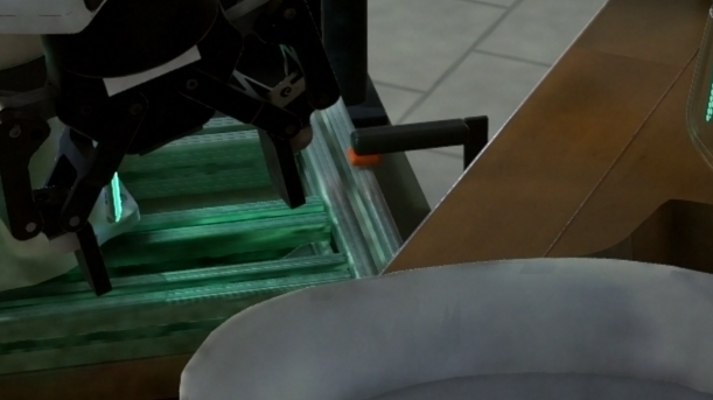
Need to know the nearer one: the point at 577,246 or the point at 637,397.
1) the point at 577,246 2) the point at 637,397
2
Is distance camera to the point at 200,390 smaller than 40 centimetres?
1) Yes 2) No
2
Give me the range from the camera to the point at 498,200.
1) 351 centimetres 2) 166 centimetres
2
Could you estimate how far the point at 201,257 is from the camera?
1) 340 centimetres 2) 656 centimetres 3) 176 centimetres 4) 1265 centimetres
3
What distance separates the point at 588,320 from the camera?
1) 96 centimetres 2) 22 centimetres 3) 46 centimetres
1
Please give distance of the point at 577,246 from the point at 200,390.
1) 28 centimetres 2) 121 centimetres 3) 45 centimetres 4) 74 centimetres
4
